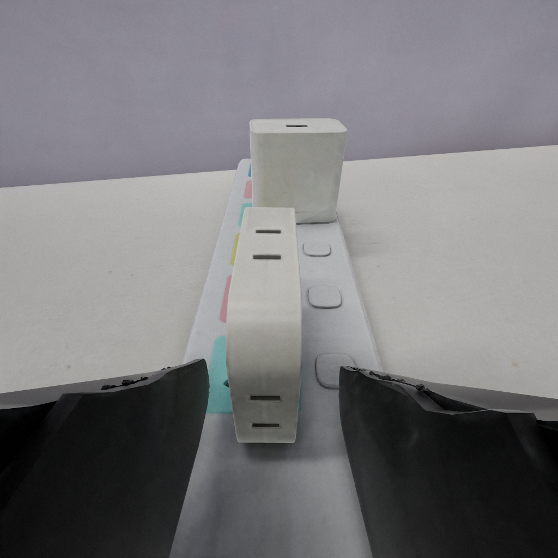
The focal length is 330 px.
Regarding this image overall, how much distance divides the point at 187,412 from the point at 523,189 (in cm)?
39.7

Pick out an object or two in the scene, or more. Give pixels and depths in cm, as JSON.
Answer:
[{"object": "white charger plug", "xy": [281, 150], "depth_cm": 18.1}, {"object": "white plug adapter", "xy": [264, 416], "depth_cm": 8.1}]

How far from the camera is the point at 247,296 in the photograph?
72 millimetres

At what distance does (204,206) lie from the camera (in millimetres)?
298

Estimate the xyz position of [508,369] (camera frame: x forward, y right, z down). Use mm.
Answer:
(162, 114, 45)

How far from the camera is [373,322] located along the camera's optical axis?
7.33 inches

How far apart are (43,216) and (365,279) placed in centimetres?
27.2

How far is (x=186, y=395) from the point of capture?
75 millimetres

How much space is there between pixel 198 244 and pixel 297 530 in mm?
198

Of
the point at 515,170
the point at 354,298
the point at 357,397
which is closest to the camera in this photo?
the point at 357,397

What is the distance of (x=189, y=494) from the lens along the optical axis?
0.299 feet

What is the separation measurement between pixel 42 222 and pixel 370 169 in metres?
0.329

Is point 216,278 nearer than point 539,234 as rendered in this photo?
Yes

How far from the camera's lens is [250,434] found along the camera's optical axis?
0.087 metres

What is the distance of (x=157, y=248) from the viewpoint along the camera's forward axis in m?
0.243

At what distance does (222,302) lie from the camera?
152 millimetres

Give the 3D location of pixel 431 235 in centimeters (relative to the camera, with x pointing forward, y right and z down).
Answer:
(26.2, 12.3, -3.5)

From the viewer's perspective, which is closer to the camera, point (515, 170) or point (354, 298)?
point (354, 298)
